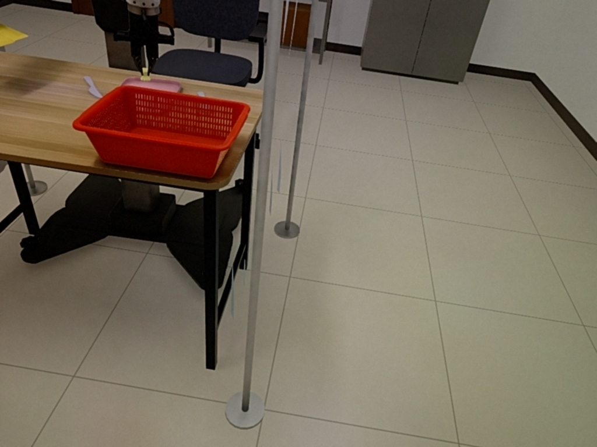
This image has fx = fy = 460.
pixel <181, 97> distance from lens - 117 centimetres
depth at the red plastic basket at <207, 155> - 100 centimetres
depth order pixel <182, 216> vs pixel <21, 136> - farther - Pixel <182, 216>
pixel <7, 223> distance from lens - 175 centimetres
